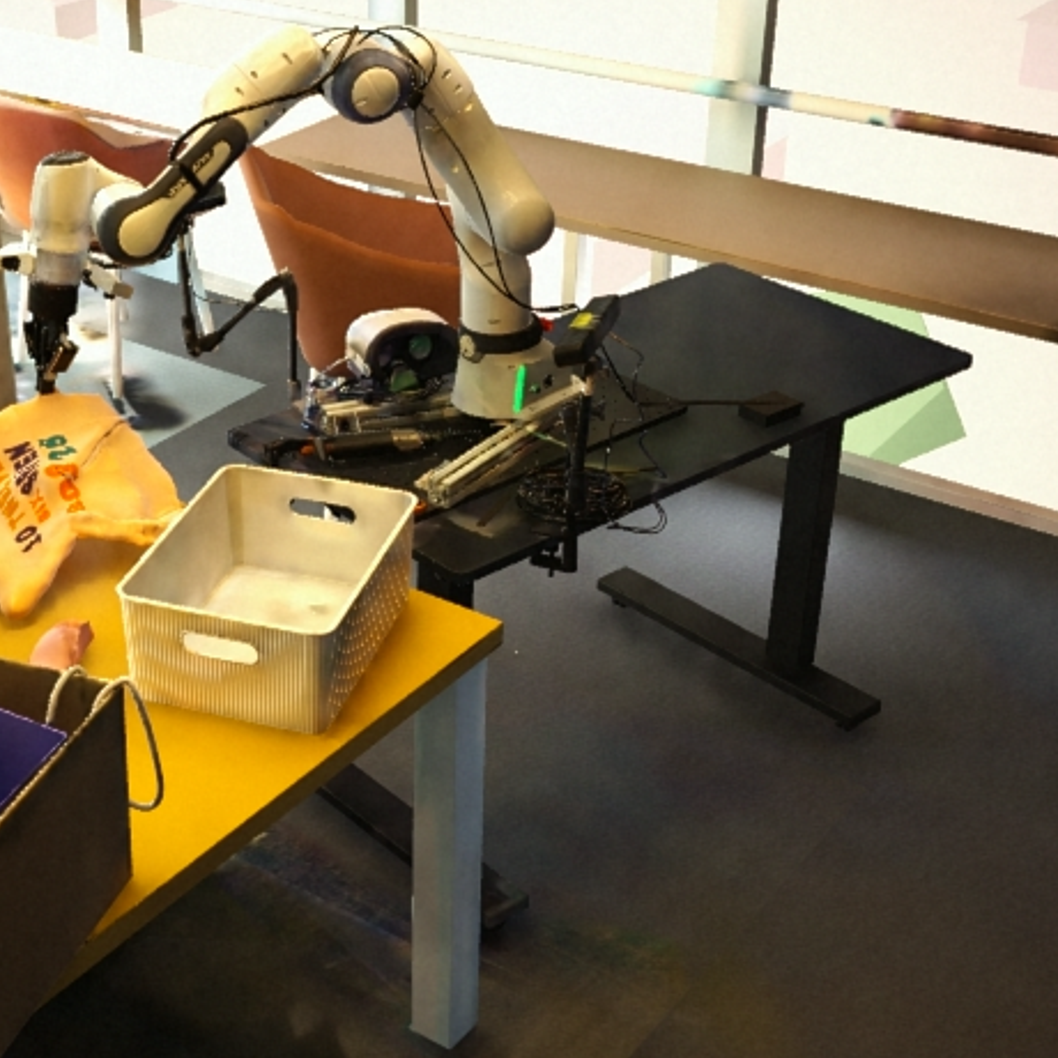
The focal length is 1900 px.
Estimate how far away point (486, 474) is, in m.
2.94
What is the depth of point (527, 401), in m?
3.03
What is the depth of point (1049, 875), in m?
3.22
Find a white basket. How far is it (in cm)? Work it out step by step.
Location: (240, 550)
Endpoints: (129, 573), (395, 619)
Size in pixels = √((395 − 129)² + (619 − 573)²) = 270 px
Physical size ≈ 37.7 cm
Depth = focal length × physical size ÷ size in pixels = 1900 × 37.7 ÷ 270 = 265.3 cm
